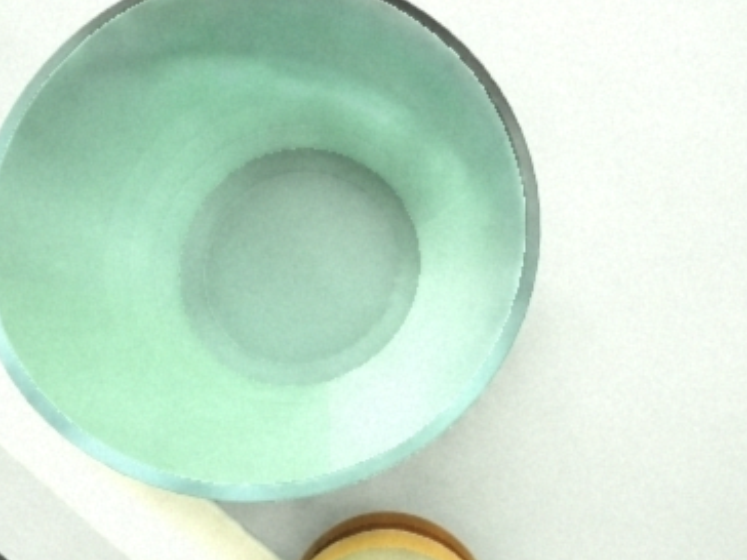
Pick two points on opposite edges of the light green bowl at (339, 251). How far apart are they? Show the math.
Real span: about 16.2 cm
Edge pixels: (10, 110), (504, 357)
Span in the image = sqrt((504 - 10)^2 + (357 - 110)^2) = 552 px
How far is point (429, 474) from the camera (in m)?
0.21
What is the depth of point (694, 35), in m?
0.25
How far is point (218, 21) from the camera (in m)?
0.18
